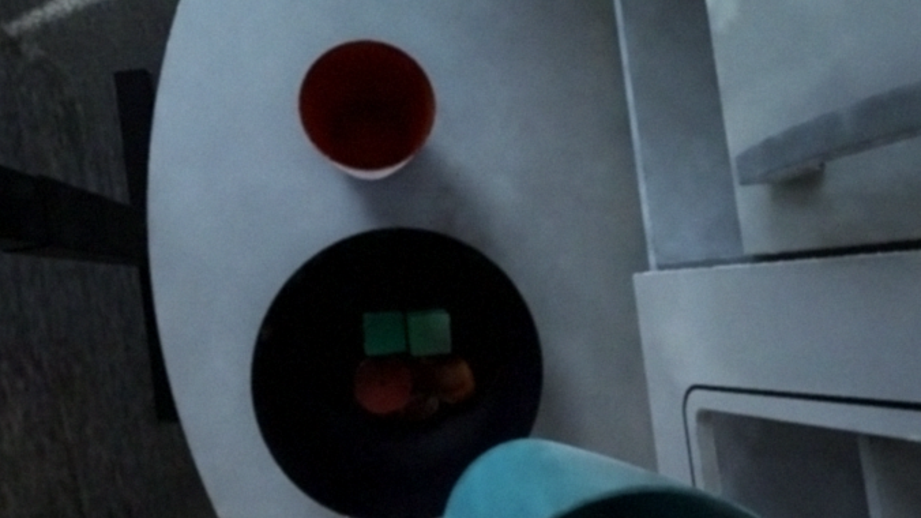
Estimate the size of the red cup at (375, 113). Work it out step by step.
Actual size ≈ 8.8 cm
Endpoints: (319, 57), (415, 153)
Size in pixels = sqrt((415 - 319)^2 + (153 - 57)^2) = 136 px
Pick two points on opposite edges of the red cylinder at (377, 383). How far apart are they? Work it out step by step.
Actual size ≈ 3.8 cm
Endpoints: (352, 383), (411, 383)
Size in pixels = 411 - 352 = 59 px
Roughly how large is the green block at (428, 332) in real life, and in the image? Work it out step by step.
Actual size ≈ 2.8 cm
Endpoints: (427, 311), (430, 354)
Size in pixels = sqrt((430 - 427)^2 + (354 - 311)^2) = 43 px
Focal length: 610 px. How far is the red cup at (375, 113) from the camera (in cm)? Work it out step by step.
Distance = focal length * actual size / size in pixels = 610 * 8.8 / 136 = 39.5 cm
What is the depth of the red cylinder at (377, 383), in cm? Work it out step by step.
Distance = focal length * actual size / size in pixels = 610 * 3.8 / 59 = 39.3 cm
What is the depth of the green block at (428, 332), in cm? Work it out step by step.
Distance = focal length * actual size / size in pixels = 610 * 2.8 / 43 = 39.7 cm
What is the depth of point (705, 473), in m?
0.312
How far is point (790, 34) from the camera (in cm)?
22.4
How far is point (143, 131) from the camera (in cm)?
102.7
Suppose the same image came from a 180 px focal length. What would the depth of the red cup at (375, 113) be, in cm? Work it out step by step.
Distance = focal length * actual size / size in pixels = 180 * 8.8 / 136 = 11.6 cm
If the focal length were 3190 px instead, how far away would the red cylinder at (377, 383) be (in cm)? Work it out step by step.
Distance = focal length * actual size / size in pixels = 3190 * 3.8 / 59 = 205.5 cm
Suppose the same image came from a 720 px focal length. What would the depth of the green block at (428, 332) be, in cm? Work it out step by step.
Distance = focal length * actual size / size in pixels = 720 * 2.8 / 43 = 46.9 cm
